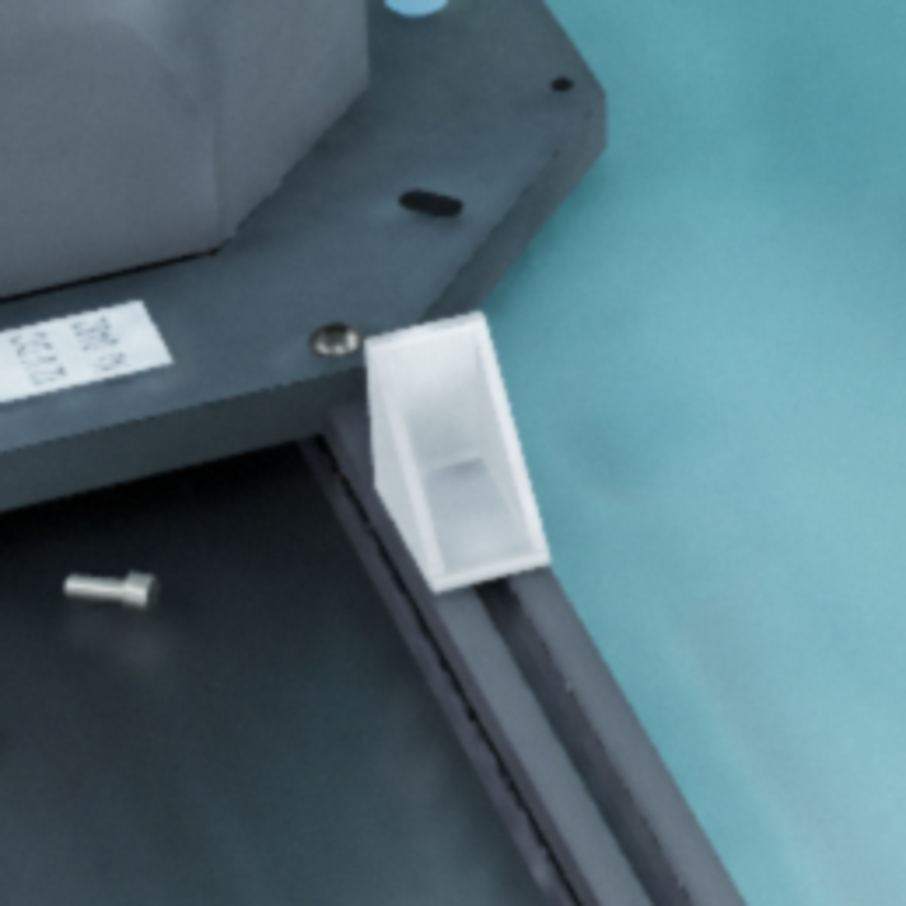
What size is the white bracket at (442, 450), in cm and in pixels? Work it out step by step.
Physical size ≈ 4.0 cm
Edges: (410, 329), (478, 580)
Apparent size = √((478 - 410)² + (580 - 329)²) = 260 px
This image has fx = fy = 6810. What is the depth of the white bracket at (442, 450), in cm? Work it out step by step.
Distance = focal length · physical size / apparent size = 6810 · 4.0 / 260 = 104.8 cm
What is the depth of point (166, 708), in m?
1.04
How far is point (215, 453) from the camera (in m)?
1.07
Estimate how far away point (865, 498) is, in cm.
108.0
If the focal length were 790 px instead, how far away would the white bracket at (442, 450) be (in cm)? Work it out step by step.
Distance = focal length · physical size / apparent size = 790 · 4.0 / 260 = 12.2 cm
